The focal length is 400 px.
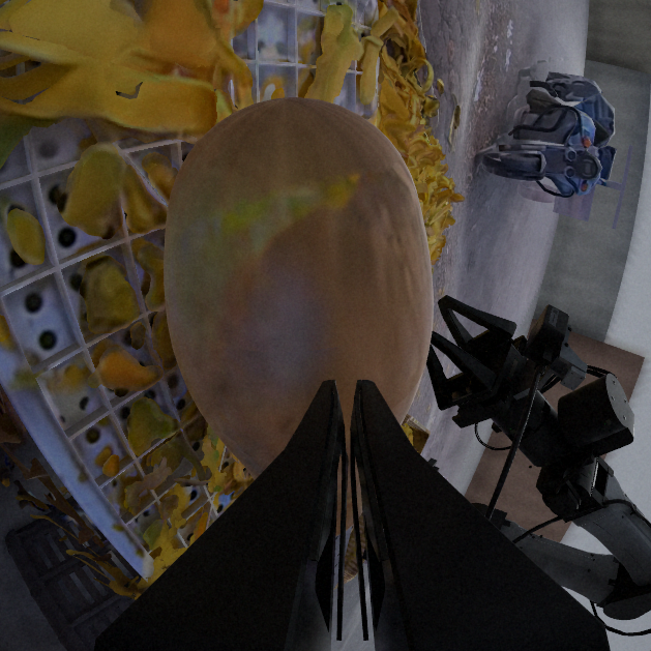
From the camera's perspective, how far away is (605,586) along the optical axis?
0.366m

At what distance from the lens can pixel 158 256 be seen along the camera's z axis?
7.79 inches

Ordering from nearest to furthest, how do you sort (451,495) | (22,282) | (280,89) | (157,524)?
1. (451,495)
2. (22,282)
3. (280,89)
4. (157,524)

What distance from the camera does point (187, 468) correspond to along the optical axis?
10.54 inches

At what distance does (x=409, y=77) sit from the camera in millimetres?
897

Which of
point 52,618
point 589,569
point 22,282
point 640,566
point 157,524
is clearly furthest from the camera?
point 589,569

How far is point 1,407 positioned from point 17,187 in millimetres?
274

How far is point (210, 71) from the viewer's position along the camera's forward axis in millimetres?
180

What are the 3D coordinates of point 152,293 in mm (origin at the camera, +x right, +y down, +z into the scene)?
(-93, -17, 202)

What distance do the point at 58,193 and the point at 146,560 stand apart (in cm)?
25.4

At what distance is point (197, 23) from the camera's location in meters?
0.152

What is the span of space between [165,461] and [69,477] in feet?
0.227

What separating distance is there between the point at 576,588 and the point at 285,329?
58.5cm

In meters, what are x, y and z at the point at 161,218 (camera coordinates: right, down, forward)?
(-0.085, -0.055, 0.192)

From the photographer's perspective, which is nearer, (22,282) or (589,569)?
(22,282)

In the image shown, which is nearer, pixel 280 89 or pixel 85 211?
pixel 85 211

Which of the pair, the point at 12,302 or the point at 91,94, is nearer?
the point at 91,94

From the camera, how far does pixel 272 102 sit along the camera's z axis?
0.437ft

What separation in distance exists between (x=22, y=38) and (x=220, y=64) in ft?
0.425

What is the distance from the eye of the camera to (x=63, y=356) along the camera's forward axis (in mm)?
166

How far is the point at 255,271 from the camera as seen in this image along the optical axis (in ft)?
0.412

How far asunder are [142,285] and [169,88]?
10.4 centimetres

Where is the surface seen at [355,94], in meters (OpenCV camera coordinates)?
(0.023, -0.190, 0.294)
